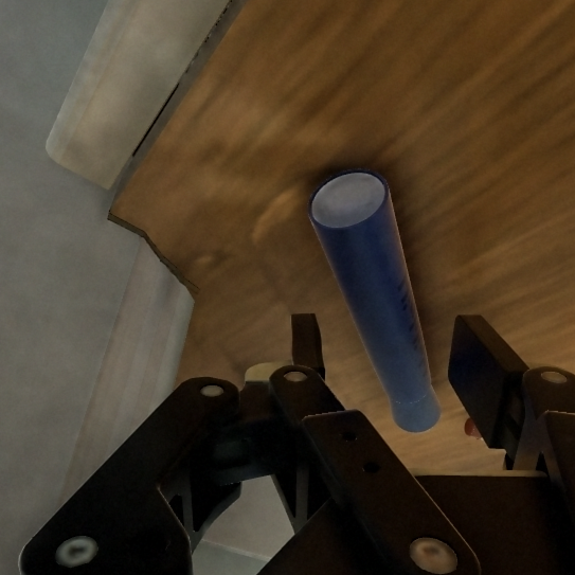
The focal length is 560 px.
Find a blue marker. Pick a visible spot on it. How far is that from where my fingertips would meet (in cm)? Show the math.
Where the fingertips would meet: at (380, 343), depth ≈ 17.0 cm
Blue marker: at (382, 293), depth ≈ 14.2 cm
Forward = object depth − fingertip depth = 14.2 − 17.0 = -2.8 cm
Right of the fingertips ≈ -0.6 cm
Down from the fingertips ≈ -1.2 cm
Total distance = √(forward² + right² + down²) = √((-2.8)² + (-0.6)² + (-1.2)²) = 3.1 cm
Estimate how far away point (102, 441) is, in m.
0.142
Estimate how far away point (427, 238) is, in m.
0.148
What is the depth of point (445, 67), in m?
0.108
